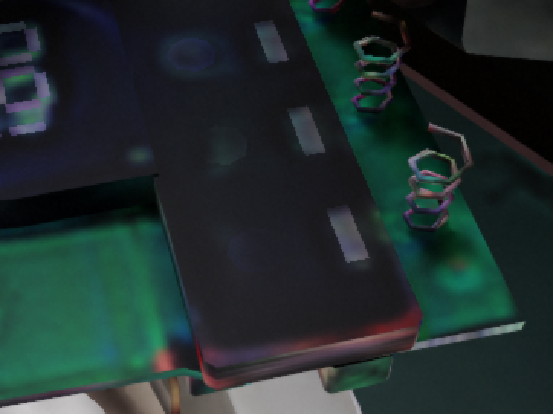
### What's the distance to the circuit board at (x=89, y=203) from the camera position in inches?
4.6 inches

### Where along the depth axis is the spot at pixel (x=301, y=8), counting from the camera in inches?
5.6 inches

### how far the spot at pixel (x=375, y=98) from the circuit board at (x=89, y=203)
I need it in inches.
1.5 inches

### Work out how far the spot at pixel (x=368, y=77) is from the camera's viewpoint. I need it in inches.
4.9 inches

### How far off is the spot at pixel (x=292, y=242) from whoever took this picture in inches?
4.4 inches

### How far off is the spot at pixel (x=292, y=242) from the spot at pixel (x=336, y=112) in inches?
0.9 inches

